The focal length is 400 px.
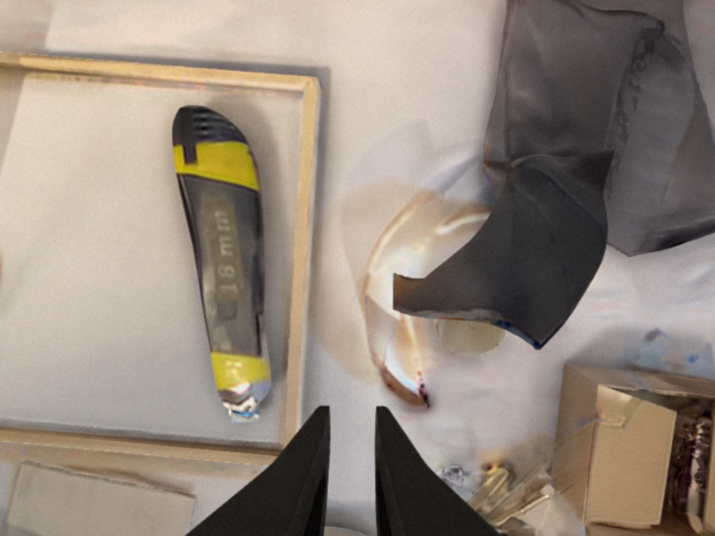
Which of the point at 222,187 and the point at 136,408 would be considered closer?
the point at 222,187

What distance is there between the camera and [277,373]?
0.713 feet

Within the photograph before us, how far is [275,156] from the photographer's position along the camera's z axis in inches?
8.53

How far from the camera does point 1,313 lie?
0.219 m

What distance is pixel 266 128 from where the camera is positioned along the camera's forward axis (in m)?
0.217

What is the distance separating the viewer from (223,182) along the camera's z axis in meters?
0.197

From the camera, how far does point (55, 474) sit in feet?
0.744

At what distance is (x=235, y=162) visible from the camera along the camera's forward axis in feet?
0.649

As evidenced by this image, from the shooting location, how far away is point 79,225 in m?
0.218

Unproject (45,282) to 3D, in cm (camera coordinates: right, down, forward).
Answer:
(-17.0, 0.8, 21.8)

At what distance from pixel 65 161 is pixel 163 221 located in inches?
2.46

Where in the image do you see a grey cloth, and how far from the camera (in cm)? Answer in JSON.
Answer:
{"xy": [571, 87], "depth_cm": 20.5}

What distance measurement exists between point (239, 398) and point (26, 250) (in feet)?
0.471

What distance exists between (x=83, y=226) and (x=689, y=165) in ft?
1.101

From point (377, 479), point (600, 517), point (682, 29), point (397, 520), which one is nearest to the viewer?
point (397, 520)

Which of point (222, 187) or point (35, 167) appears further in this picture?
point (35, 167)

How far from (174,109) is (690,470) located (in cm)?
33.0

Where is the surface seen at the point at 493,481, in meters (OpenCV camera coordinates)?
(0.076, 0.120, 0.225)
